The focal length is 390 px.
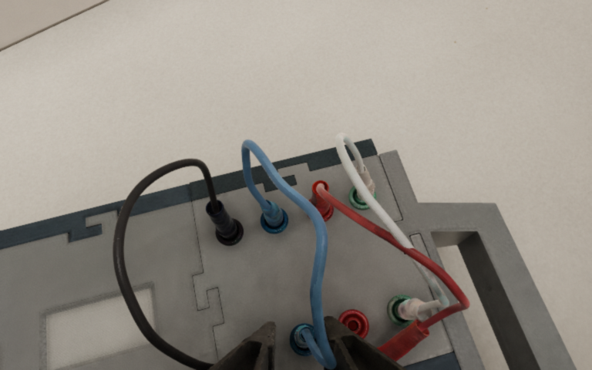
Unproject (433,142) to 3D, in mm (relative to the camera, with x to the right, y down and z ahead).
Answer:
(107, -33, 307)

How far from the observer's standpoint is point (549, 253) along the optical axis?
27.2cm

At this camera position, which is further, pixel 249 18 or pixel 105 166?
pixel 249 18

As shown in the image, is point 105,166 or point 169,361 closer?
point 169,361

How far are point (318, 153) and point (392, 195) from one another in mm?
44

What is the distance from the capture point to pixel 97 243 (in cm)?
19.2

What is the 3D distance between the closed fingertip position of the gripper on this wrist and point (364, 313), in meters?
0.044

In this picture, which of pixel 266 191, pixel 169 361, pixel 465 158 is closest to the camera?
pixel 169 361

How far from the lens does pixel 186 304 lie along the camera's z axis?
0.592 ft

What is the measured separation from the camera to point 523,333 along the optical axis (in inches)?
6.81

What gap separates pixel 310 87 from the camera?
1.078 ft

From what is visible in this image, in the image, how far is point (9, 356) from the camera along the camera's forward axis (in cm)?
17.4

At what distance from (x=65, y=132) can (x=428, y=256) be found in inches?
11.48

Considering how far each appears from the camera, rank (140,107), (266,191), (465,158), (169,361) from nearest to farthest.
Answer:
1. (169,361)
2. (266,191)
3. (465,158)
4. (140,107)

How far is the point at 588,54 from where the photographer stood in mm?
335

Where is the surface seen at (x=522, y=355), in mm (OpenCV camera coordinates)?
(103, 78, 179)

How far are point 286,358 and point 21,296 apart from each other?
0.127 meters

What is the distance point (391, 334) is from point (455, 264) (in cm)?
11.9

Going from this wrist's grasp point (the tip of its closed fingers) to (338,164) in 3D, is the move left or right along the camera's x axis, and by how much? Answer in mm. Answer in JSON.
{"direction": "right", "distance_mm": 21}

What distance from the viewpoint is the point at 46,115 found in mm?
324

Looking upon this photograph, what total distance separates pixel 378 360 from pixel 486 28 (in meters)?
0.334

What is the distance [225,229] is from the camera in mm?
178

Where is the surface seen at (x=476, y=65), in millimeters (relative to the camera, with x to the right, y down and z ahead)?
(153, -101, 333)

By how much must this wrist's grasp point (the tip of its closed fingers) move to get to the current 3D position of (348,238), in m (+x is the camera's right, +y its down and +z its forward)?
(0.024, -0.034, 0.045)

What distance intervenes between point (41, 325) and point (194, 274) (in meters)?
0.072

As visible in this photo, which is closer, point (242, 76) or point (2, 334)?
point (2, 334)
